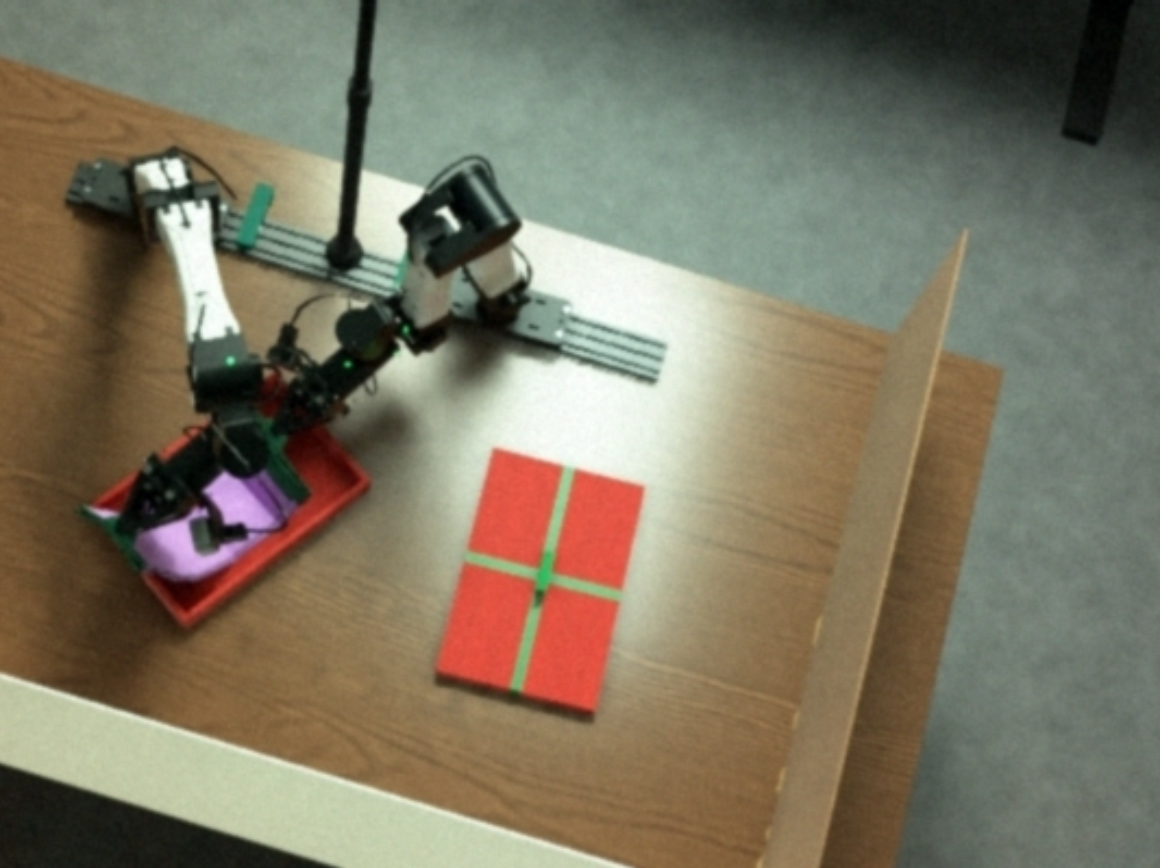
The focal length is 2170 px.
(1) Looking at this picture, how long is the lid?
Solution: 0.33 m
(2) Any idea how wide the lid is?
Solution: 0.22 m
